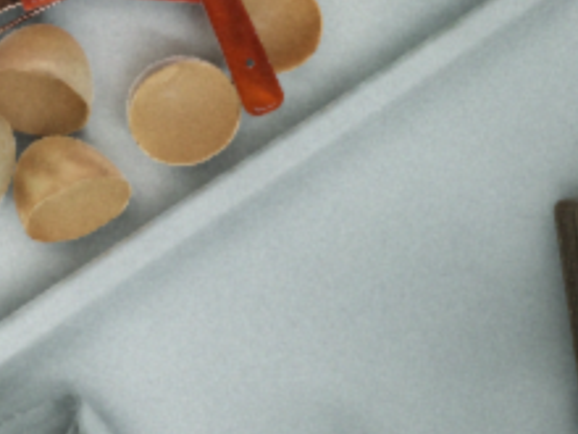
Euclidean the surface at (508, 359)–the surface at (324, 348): 9 cm
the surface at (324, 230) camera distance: 49 cm
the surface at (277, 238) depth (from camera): 49 cm
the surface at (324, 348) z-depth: 50 cm
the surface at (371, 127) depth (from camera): 49 cm
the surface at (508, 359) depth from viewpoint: 52 cm
